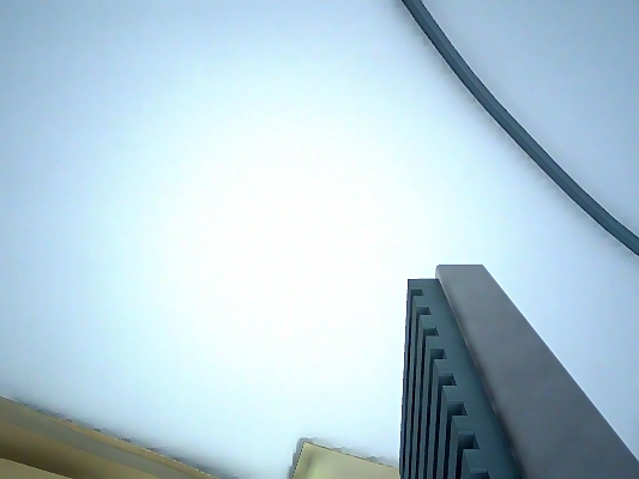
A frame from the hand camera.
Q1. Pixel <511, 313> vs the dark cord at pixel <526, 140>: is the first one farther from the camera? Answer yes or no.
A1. No.

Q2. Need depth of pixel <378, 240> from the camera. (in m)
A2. Around 0.186m.

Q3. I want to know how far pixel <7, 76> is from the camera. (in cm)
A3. The depth is 17.7cm.

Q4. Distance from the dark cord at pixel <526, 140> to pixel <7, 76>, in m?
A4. I get 0.106m.

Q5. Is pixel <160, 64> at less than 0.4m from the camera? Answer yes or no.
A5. Yes.

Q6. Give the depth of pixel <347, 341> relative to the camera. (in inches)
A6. Depth: 7.6in.

